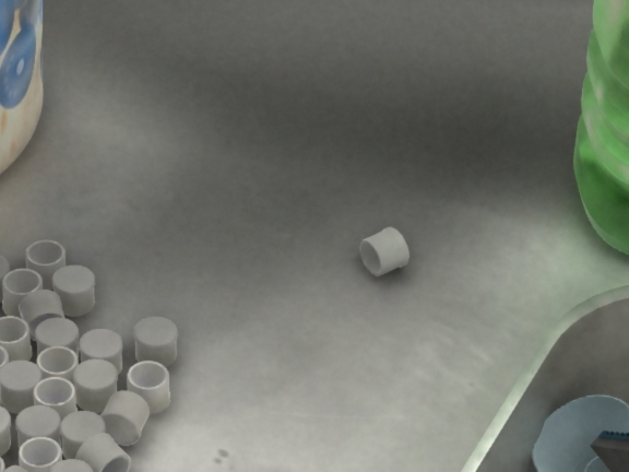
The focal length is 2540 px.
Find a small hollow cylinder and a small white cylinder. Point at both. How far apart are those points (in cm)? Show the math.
Small hollow cylinder: at (374, 248), depth ≈ 124.6 cm
Small white cylinder: at (120, 423), depth ≈ 116.1 cm
Gap across the image ≈ 14.5 cm
Depth gap = 124.6 − 116.1 = 8.5 cm
Straight-line distance = √(gap across the image² + depth gap²) = √(14.5² + 8.5²) = 16.8 cm
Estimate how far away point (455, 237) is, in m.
1.279
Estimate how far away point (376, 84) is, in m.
1.372
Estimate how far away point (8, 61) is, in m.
1.273
